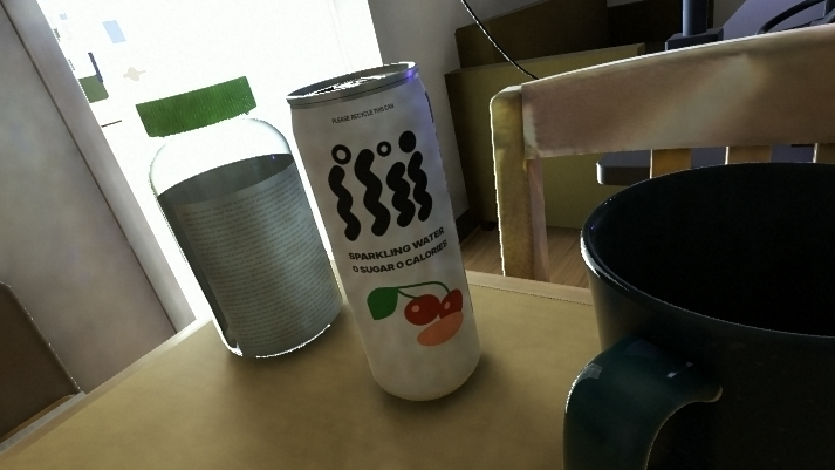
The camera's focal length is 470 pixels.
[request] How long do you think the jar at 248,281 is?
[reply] roughly 5.3 in
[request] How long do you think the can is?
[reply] roughly 5.8 in
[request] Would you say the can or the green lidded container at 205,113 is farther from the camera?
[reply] the green lidded container
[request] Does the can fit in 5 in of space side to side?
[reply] yes
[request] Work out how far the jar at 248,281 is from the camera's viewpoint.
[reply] roughly 10.2 in
